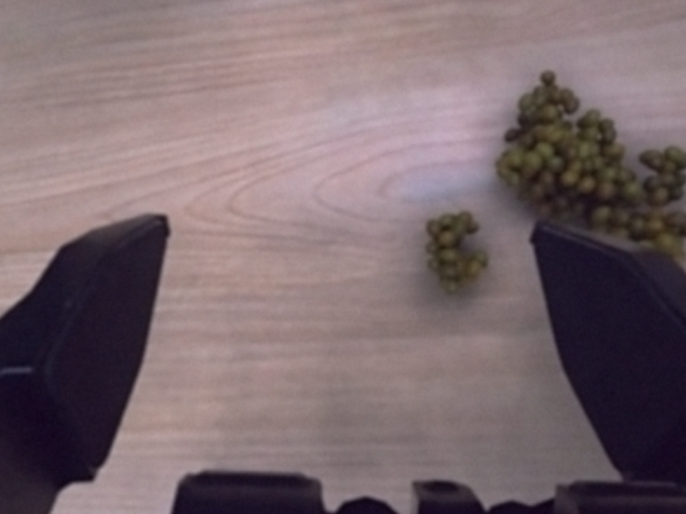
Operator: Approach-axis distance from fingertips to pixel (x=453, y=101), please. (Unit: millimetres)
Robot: 61 millimeters
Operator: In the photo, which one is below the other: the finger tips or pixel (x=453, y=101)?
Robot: the finger tips
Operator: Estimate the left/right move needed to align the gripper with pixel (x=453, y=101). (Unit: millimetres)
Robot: right 33 millimeters
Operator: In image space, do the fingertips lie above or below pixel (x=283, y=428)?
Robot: above
